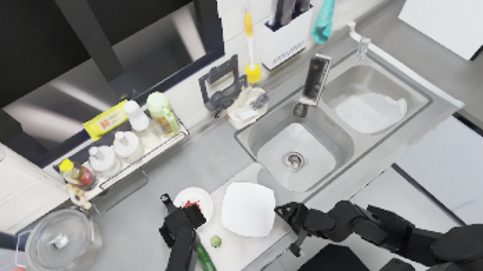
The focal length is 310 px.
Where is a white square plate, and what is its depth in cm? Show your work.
Position in the image: (242, 219)
Endpoints: (248, 182), (248, 236)
Span in pixels = 236 - 182 = 54 px
Actual span ~ 18.3 cm
Depth = focal length * actual span / span in pixels = 310 * 18.3 / 54 = 105.1 cm
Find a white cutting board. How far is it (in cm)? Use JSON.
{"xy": [226, 262], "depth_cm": 103.4}
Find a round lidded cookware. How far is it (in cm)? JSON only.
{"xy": [67, 228], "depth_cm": 104.9}
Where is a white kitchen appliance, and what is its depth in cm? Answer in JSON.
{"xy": [475, 2], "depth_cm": 115.8}
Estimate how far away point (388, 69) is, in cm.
136.2
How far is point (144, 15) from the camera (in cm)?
113.3
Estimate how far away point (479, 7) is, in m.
1.16
